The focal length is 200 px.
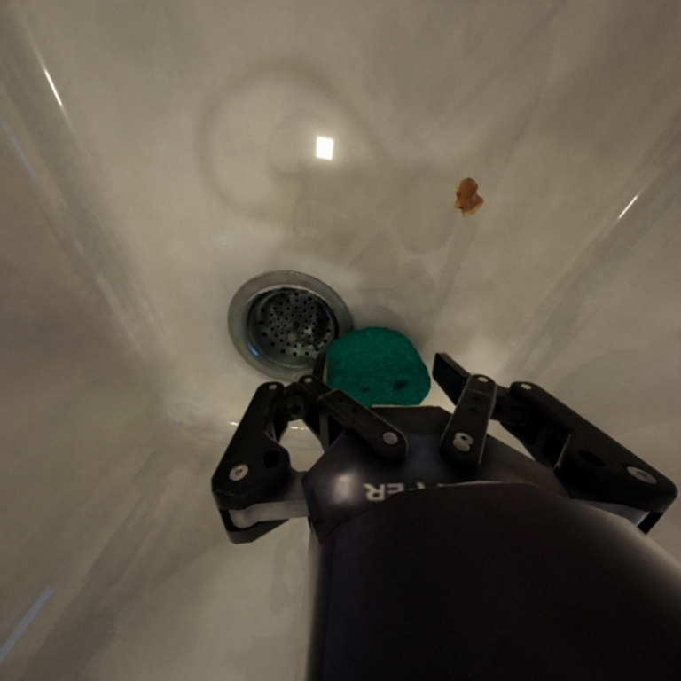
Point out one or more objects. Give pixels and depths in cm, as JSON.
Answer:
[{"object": "drain strainer", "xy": [289, 313], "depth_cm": 19.2}]

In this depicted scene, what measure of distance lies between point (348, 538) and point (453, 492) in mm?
22

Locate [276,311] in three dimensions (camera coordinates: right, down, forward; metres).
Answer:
(-0.061, -0.027, 0.191)

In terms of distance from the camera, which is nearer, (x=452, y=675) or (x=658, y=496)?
(x=452, y=675)

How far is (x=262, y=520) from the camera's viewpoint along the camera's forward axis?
67mm

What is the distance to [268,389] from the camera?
0.11 metres

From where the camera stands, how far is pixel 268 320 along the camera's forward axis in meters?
0.20

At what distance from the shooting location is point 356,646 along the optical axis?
0.091 ft

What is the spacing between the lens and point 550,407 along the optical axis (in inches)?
3.59

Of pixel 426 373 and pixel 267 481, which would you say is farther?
pixel 426 373

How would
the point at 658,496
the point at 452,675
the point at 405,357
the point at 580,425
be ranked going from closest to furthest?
the point at 452,675 → the point at 658,496 → the point at 580,425 → the point at 405,357

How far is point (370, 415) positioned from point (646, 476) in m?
0.08

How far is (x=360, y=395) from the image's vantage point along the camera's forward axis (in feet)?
0.53

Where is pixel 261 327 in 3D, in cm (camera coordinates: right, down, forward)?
(-7.7, -1.2, 19.7)

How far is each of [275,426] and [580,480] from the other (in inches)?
4.85

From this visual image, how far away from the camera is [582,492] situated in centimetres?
6.6

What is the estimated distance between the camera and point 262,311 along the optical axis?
18.6cm

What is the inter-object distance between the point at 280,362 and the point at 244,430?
0.426 ft
